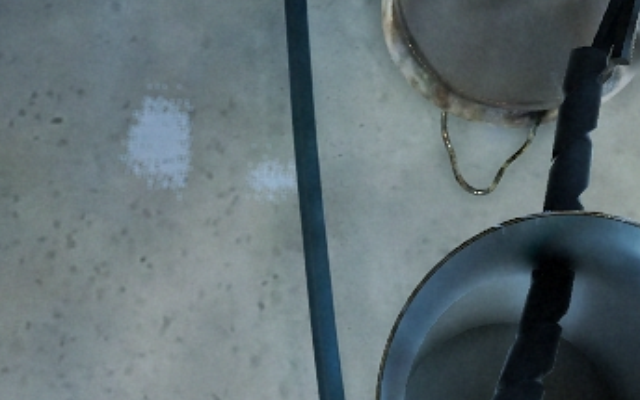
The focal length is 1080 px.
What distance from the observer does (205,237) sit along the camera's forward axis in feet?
1.291

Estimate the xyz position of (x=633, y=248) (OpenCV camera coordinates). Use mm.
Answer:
(68, 10, 230)

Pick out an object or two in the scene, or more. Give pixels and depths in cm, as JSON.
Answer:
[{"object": "small strainer", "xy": [453, 13], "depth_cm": 36.9}]

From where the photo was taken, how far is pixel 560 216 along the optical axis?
0.736ft

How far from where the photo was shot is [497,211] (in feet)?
1.270

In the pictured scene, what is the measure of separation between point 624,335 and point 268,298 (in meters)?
0.127

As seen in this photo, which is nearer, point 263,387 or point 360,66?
point 263,387

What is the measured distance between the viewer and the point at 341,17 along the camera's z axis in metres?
0.410

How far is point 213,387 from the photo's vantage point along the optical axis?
0.380 metres

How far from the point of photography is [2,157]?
0.407 meters

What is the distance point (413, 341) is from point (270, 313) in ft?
0.498

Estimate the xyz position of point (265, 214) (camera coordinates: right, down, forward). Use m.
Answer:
(-0.020, 0.005, 0.394)

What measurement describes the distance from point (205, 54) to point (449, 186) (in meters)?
0.105

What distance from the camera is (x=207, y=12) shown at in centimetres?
41.5

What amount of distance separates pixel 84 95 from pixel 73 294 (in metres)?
0.075

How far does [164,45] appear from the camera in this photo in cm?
41.3

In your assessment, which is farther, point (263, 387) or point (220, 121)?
point (220, 121)
